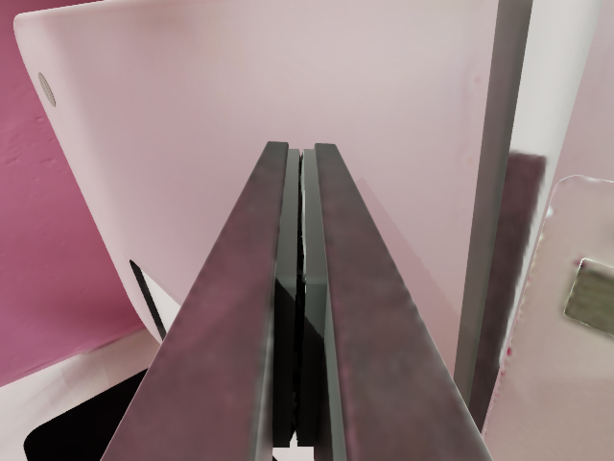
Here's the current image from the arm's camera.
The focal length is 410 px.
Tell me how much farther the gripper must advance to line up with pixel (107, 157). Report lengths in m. Approx. 0.154 m.
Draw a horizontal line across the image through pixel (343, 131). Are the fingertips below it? Yes.
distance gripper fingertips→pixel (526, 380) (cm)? Approx. 8.6 cm.
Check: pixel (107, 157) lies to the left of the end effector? Yes.
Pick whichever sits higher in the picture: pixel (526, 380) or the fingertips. The fingertips.
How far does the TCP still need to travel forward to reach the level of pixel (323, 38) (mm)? Approx. 12 mm.
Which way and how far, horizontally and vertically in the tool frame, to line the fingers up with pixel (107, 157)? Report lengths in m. Left 0.111 m, down 0.036 m.
